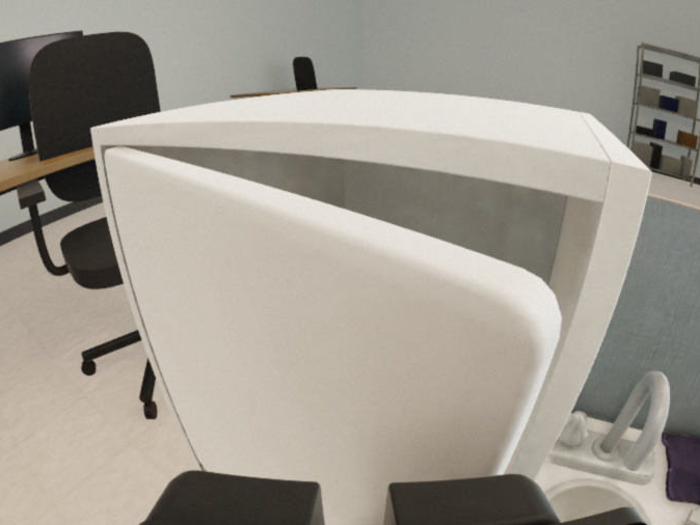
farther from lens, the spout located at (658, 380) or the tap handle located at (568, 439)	the tap handle
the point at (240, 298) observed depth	5 in
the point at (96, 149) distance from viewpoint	9 in
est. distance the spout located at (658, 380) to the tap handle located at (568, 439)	6 in
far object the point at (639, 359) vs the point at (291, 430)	the point at (639, 359)
